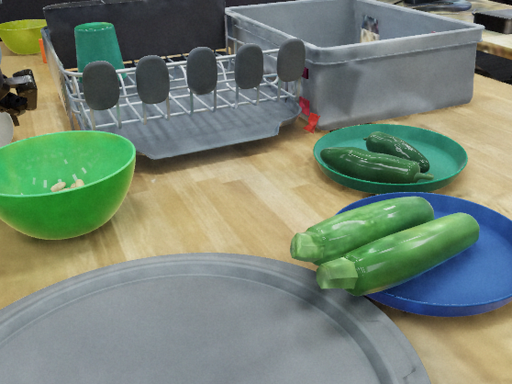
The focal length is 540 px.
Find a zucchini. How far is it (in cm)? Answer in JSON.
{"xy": [386, 264], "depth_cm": 41.0}
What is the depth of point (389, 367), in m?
0.37
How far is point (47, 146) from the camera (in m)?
0.61
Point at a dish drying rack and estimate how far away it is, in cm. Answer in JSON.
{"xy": [187, 105], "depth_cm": 81.5}
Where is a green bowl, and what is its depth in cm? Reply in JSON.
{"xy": [71, 213], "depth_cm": 50.1}
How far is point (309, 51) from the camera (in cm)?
74.5
